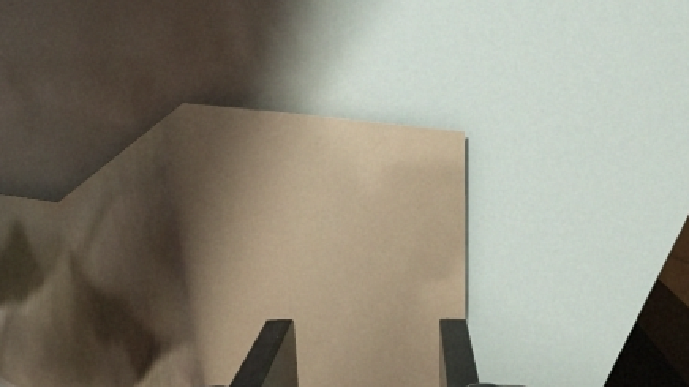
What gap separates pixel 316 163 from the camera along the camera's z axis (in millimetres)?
197

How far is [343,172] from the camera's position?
7.74 inches

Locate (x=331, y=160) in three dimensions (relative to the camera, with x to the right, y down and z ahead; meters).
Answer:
(-0.003, -0.010, 0.196)

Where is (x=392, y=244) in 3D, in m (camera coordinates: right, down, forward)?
(0.017, 0.017, 0.199)

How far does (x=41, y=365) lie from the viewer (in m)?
0.22

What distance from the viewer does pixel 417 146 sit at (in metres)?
0.19

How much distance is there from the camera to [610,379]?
23.46 inches

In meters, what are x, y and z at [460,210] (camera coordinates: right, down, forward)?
(0.038, 0.006, 0.196)

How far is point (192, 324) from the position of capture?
210 mm

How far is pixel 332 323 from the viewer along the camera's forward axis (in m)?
0.21

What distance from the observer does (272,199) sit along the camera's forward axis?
200 millimetres

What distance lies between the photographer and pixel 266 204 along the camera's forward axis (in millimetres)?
201
